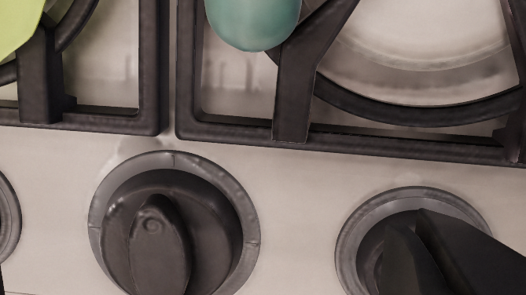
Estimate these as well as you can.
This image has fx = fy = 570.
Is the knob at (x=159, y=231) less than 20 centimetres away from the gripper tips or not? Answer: Yes
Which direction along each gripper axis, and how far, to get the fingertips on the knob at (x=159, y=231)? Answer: Left by 1.5 centimetres, then down by 3.0 centimetres, then forward by 7.8 centimetres
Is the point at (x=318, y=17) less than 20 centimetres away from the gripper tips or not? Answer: Yes
